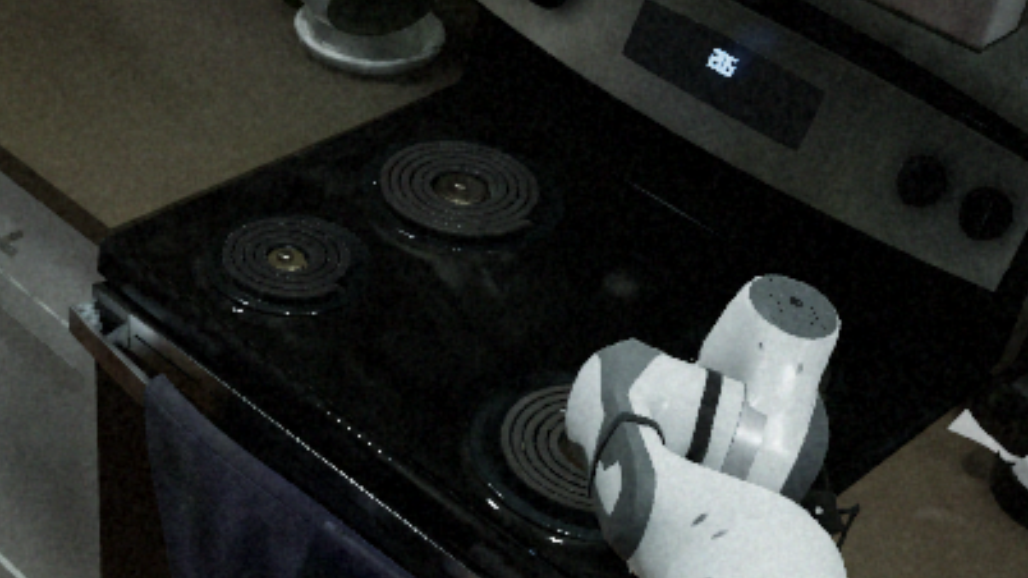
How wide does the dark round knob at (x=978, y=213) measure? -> approximately 0.05 m
